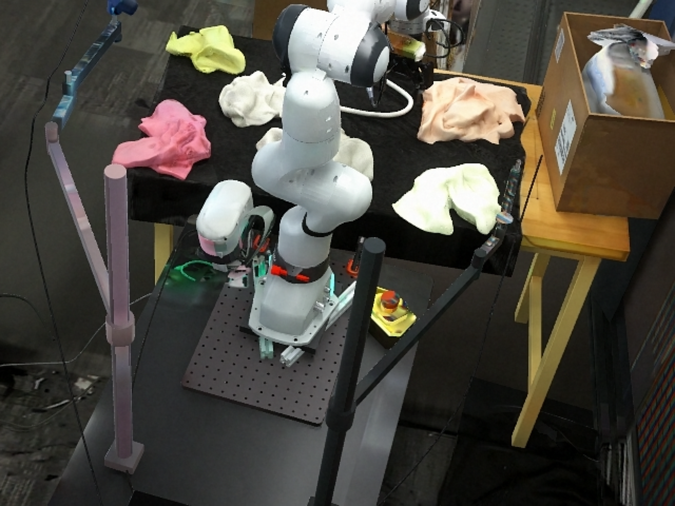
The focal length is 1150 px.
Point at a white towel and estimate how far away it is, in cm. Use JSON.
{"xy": [264, 98], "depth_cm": 289.2}
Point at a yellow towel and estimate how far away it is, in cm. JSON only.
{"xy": [203, 47], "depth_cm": 301.1}
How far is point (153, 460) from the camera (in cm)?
227.9
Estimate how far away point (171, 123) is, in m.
2.776
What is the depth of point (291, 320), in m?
2.429
